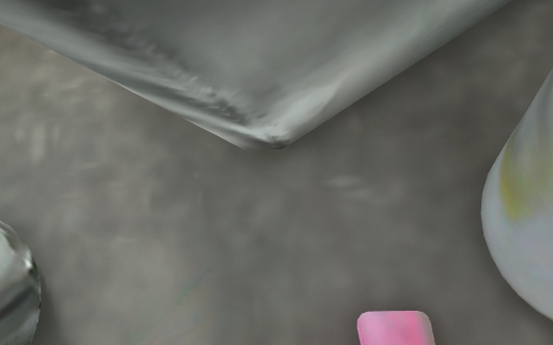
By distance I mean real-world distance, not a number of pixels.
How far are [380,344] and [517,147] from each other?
76 mm

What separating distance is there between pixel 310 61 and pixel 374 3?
0.023 meters

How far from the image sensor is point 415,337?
17.3 cm

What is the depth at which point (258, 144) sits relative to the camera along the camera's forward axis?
0.194 metres

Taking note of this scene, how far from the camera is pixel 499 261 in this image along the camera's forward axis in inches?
6.82

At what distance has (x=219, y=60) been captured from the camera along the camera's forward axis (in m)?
0.126

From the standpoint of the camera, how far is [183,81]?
0.125 metres

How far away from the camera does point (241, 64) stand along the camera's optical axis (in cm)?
13.3

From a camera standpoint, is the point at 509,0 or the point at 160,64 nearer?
the point at 160,64

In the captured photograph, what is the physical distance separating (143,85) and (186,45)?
0.064 feet

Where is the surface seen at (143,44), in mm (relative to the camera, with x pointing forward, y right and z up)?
(106, -25, 25)

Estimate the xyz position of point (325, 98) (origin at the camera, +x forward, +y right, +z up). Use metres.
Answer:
(0.181, 0.016, 0.024)

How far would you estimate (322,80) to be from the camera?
0.548 feet

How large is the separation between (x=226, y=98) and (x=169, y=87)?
19 millimetres

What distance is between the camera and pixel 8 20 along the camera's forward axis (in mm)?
93

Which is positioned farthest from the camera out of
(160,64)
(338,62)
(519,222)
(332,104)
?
(332,104)

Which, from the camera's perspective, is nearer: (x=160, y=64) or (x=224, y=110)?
(x=160, y=64)

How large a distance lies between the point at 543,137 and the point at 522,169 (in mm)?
19

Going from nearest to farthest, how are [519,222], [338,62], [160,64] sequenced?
[160,64] < [519,222] < [338,62]

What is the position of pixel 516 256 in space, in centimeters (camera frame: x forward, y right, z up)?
(15.3, 6.7, -2.3)

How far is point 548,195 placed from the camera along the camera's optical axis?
113 mm

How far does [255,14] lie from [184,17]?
18 mm

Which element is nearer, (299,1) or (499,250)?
(299,1)
